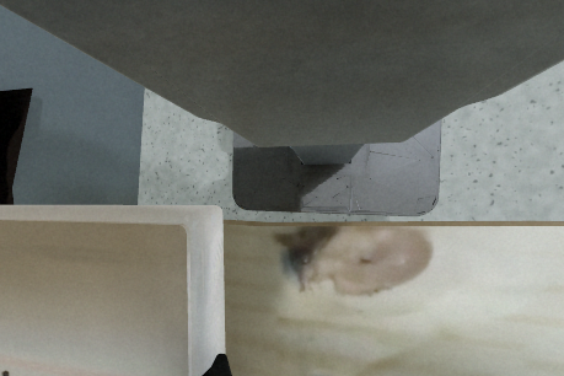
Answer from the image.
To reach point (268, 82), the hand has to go right.
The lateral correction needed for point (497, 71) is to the right.
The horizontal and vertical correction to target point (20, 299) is 8.5 cm left and 2.5 cm up.
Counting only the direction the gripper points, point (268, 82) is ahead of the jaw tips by 2.5 cm.
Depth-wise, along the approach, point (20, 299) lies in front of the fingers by 1.0 cm.
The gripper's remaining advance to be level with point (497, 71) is 1.1 cm.
